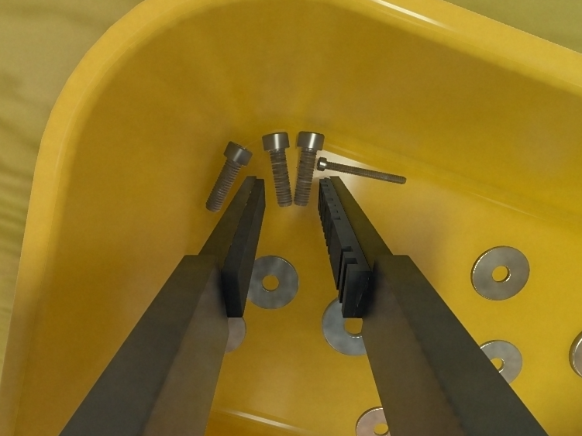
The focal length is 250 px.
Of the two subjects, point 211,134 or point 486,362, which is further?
point 211,134

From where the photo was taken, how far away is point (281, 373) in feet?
0.39

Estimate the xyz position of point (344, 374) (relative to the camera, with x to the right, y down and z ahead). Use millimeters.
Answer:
(25, 73, 119)

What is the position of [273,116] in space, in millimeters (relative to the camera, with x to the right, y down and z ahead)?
(-6, -38, 94)

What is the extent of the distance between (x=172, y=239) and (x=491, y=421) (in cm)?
9.0

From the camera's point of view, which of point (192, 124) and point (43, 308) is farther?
point (192, 124)

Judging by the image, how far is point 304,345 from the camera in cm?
11.6

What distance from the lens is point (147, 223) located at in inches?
2.86

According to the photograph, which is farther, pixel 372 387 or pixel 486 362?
pixel 372 387

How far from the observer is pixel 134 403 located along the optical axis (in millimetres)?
23

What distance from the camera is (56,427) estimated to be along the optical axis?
0.06 meters

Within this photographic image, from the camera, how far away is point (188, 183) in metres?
0.09

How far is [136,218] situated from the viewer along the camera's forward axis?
67 millimetres

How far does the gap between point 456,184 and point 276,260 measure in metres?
0.08

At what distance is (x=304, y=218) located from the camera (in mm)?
107

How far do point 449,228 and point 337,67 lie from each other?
0.278 ft

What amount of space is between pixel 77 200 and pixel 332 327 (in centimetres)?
10.2

